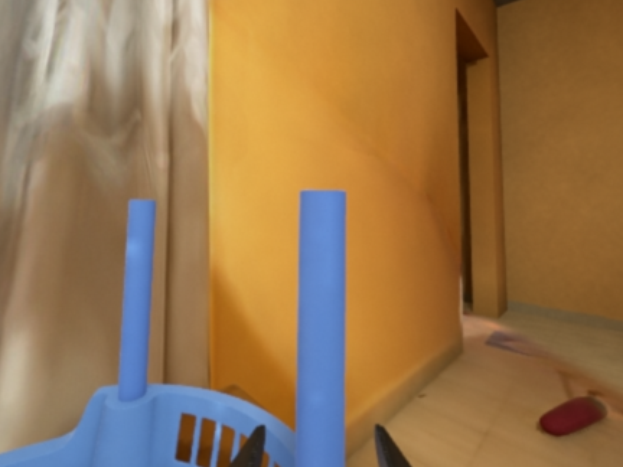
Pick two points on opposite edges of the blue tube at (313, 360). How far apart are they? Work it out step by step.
Physical size ≈ 2.0 cm
Edge pixels: (297, 360), (344, 361)
Size in the image = √((344 − 297)² + (361 − 360)²) = 47 px
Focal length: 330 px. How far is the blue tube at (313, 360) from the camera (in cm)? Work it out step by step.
Depth = focal length × physical size / size in the image = 330 × 2.0 / 47 = 14.0 cm
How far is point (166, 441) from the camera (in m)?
0.27
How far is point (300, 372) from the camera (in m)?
0.14
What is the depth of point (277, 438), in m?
0.23
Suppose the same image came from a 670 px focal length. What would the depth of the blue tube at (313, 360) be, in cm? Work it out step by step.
Depth = focal length × physical size / size in the image = 670 × 2.0 / 47 = 28.5 cm
